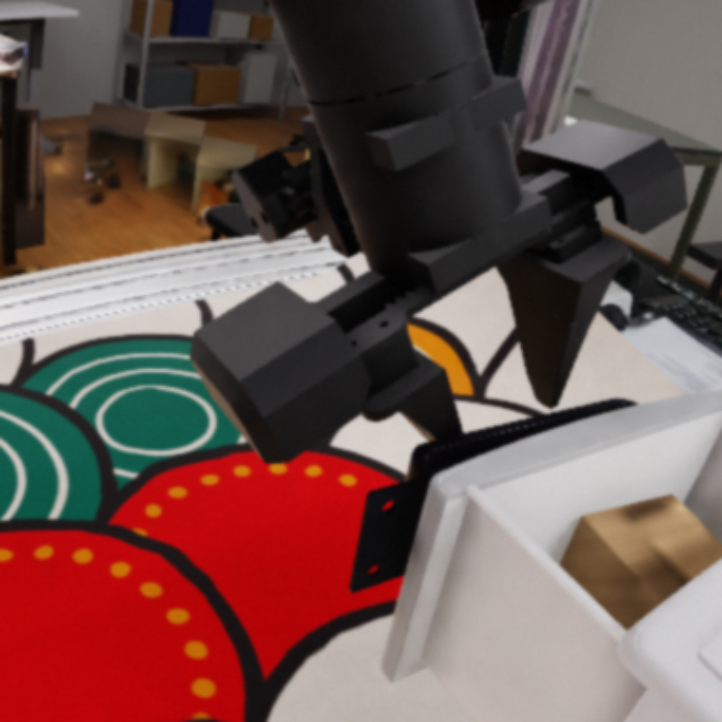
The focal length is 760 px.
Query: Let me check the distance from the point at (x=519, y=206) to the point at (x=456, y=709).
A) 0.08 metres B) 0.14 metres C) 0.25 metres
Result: C) 0.25 metres
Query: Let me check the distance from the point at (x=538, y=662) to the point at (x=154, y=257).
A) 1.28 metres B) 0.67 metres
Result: B) 0.67 metres
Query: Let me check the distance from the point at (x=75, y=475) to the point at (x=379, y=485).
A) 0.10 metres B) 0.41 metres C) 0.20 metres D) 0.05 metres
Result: C) 0.20 metres
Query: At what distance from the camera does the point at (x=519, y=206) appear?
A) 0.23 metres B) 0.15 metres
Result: A) 0.23 metres
